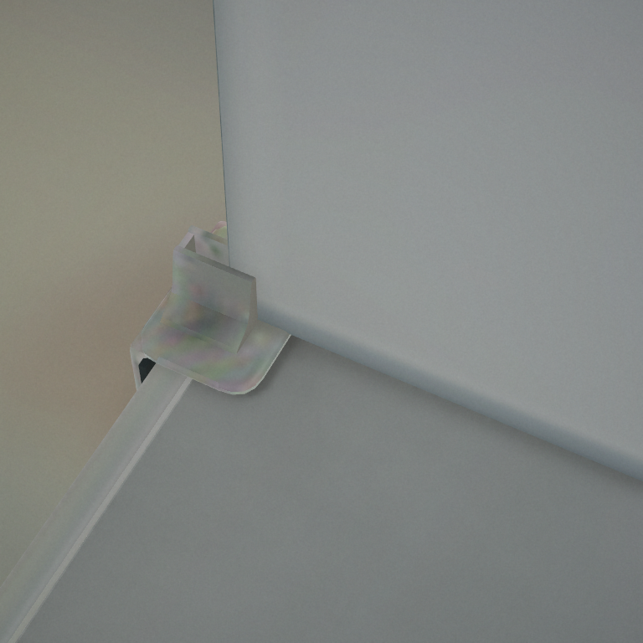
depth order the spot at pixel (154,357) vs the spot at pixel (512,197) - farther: The spot at pixel (154,357).
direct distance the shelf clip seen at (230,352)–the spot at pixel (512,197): 112 millimeters.
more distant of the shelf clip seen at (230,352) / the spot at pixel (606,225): The shelf clip seen at (230,352).
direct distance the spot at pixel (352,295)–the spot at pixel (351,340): 21 millimeters.
